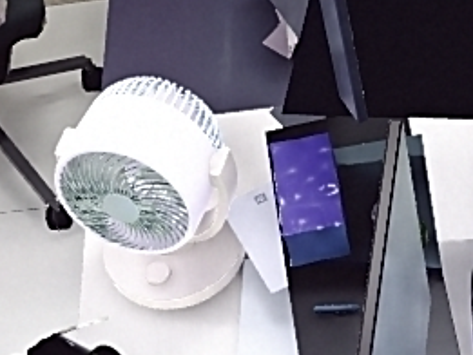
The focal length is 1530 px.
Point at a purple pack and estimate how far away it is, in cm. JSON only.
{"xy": [298, 200], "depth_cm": 193.9}
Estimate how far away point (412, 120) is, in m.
2.244
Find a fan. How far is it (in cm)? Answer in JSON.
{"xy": [174, 223], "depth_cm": 197.9}
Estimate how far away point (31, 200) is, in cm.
329.3
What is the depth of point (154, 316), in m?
2.141
